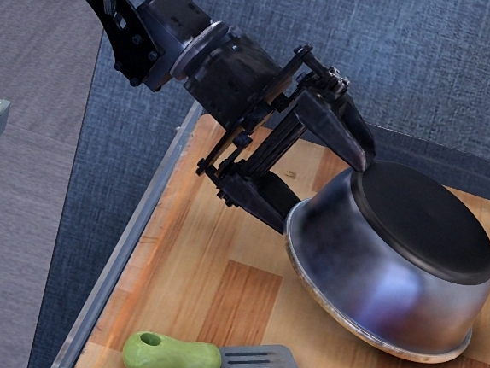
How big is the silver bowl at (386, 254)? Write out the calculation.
True size ≈ 11.1 cm
Edge pixels: (324, 187), (472, 334)
Size in pixels = sqrt((472 - 324)^2 + (334 - 187)^2) = 209 px
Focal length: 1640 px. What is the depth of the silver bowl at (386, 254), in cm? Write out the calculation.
Depth = focal length * true size / size in pixels = 1640 * 11.1 / 209 = 87.1 cm
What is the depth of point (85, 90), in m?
2.40
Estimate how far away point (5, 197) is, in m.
2.07
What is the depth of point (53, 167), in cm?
217.2
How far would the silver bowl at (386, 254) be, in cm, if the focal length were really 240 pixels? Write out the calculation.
Depth = focal length * true size / size in pixels = 240 * 11.1 / 209 = 12.7 cm
